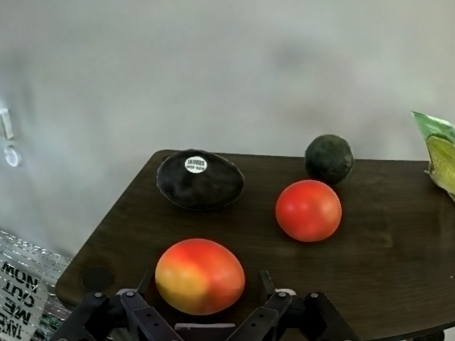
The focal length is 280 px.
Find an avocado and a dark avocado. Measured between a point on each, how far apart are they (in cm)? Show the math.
Avocado: pixel (331, 166), depth ≈ 29.0 cm
Dark avocado: pixel (210, 186), depth ≈ 26.4 cm
Offset across the image ≈ 13.8 cm
Depth offset = 29.0 − 26.4 = 2.6 cm
Straight-line distance = √(offset across the image² + depth offset²) = √(13.8² + 2.6²) = 14.0 cm
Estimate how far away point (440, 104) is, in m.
0.431
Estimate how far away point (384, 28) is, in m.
0.414
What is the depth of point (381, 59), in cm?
43.4
